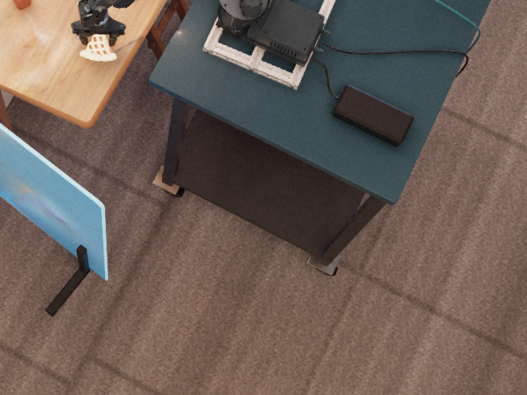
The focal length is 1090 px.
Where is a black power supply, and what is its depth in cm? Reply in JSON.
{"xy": [354, 101], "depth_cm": 202.6}
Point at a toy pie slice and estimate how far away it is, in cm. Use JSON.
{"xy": [96, 49], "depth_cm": 205.7}
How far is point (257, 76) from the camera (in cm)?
207.9
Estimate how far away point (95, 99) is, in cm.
206.3
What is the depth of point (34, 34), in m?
2.106
